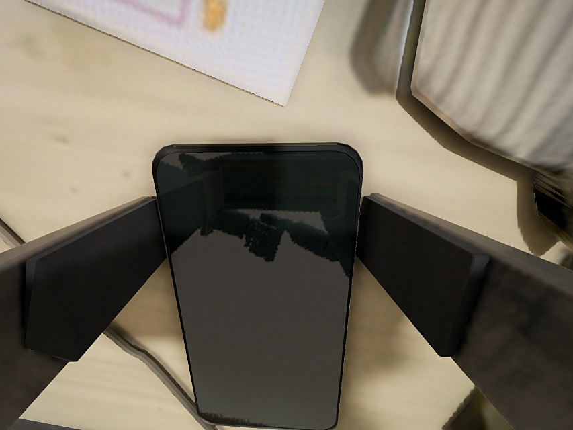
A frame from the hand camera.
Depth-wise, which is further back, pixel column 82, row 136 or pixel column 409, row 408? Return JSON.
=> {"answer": "pixel column 409, row 408"}
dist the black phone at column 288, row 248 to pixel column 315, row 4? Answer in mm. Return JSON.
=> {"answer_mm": 87}
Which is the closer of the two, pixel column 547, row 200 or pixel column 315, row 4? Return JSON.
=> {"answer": "pixel column 315, row 4"}
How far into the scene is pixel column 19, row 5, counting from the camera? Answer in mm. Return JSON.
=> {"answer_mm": 68}
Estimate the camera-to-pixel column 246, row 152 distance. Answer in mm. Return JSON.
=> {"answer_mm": 79}
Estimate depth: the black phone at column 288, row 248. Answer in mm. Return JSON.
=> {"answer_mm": 93}
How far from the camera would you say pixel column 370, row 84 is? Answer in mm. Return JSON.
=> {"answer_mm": 82}
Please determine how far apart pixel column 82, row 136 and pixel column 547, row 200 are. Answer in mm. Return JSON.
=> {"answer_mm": 190}
